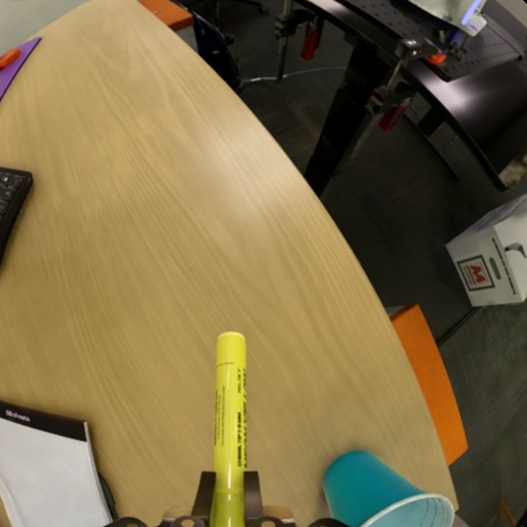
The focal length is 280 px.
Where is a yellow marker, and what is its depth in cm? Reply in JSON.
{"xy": [226, 447], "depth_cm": 12.2}
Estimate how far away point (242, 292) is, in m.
0.256
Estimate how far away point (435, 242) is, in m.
1.001
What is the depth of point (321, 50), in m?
1.126
